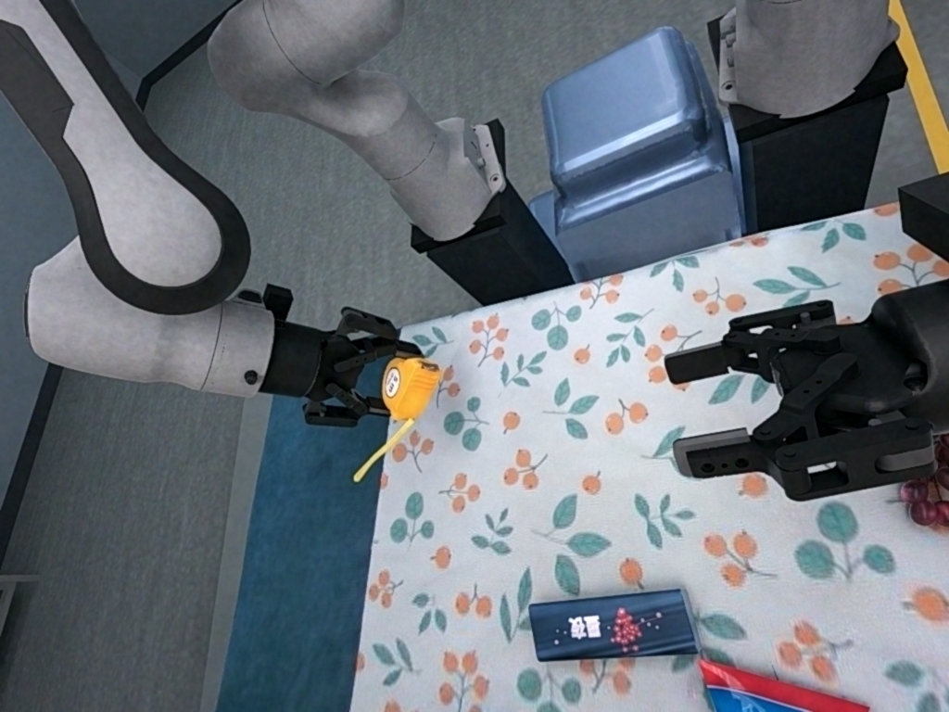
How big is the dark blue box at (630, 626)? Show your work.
True span ≈ 16.1 cm
Opposite edges: (532, 636), (695, 620)
Apparent span = √((695 − 532)² + (636 − 620)²) = 164 px
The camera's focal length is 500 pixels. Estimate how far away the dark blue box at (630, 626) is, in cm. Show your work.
Distance from the camera = focal length × true span / apparent span = 500 × 16.1 / 164 = 49.1 cm
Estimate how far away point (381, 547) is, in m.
0.702
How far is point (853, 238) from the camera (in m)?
0.537
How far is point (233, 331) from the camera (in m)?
0.442
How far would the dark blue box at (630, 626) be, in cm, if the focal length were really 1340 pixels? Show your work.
Distance from the camera = focal length × true span / apparent span = 1340 × 16.1 / 164 = 131.5 cm
